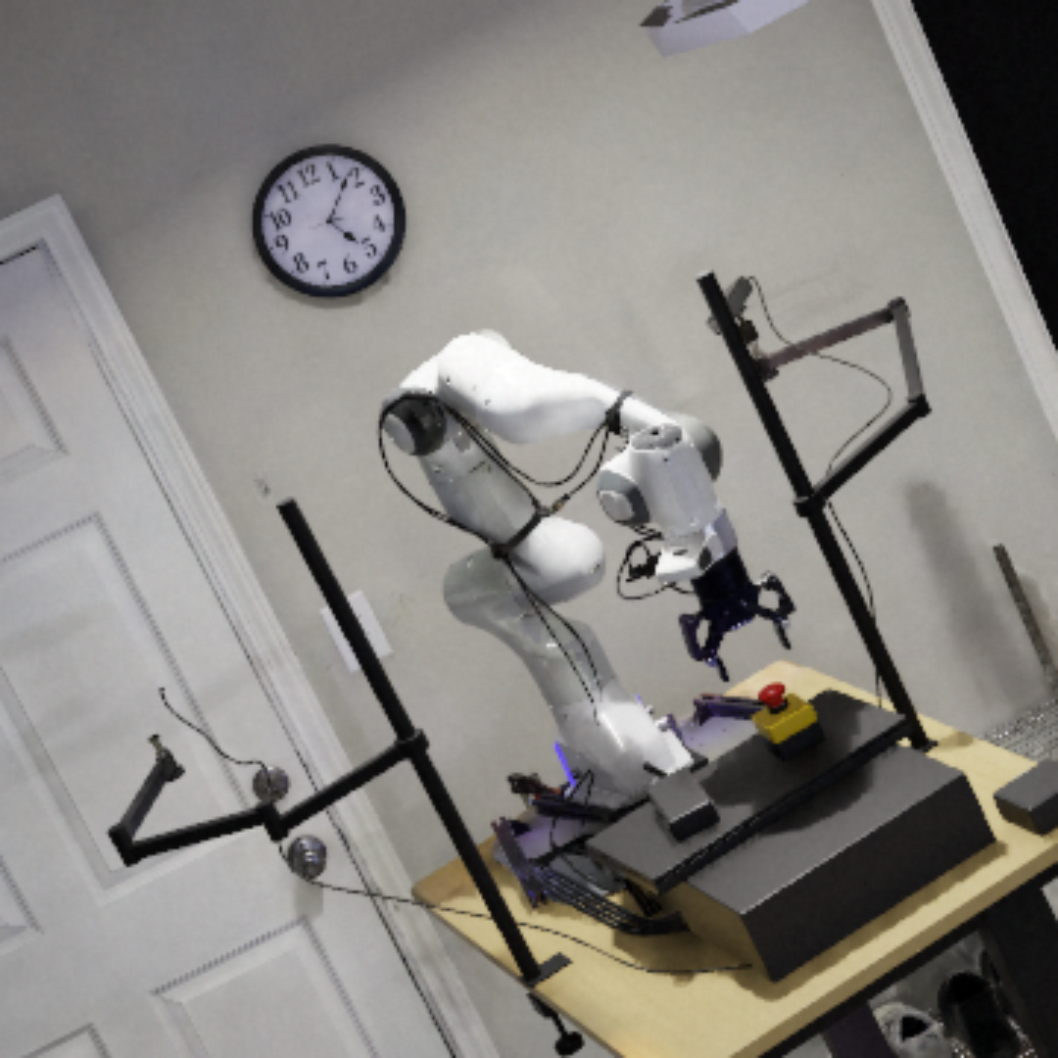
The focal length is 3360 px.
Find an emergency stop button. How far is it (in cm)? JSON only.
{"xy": [783, 730], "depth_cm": 442.1}
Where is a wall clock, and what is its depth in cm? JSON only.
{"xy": [307, 245], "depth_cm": 543.4}
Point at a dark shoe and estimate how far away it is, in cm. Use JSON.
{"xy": [968, 1015], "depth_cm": 571.1}
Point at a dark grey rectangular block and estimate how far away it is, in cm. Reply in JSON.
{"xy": [671, 797], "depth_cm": 440.4}
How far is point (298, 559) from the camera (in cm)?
556.9
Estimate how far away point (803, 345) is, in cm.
511.1
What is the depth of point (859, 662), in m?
5.839
